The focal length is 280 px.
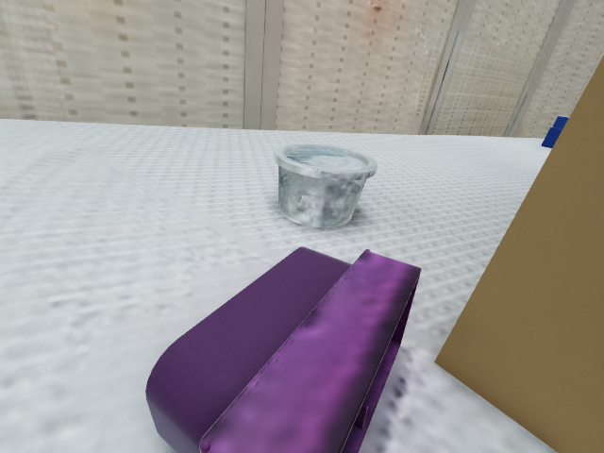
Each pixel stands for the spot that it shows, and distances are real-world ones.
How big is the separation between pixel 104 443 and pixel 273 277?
0.165 ft

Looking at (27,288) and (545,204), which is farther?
(27,288)

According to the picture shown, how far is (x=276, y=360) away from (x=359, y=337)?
1.6 cm

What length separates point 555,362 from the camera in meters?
0.066

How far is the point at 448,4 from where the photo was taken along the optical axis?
1.902 ft

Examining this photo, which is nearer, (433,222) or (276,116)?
(433,222)

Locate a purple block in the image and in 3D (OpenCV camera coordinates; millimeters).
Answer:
(285, 361), at (-3, 23, 48)

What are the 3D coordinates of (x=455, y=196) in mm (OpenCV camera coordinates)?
(127, -25, 230)

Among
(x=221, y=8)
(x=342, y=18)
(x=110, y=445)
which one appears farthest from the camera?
(x=342, y=18)

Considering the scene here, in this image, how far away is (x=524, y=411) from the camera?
7.3 centimetres

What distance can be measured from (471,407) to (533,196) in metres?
0.059

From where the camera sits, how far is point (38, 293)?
0.093m

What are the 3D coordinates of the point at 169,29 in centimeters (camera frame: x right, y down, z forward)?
(-16.8, -25.0, 35.3)

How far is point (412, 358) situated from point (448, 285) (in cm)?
4.9

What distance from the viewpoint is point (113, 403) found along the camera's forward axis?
6.7cm

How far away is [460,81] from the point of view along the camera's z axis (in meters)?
0.712

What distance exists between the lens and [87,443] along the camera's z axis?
6.0 cm

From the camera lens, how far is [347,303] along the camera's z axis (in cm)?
6.1
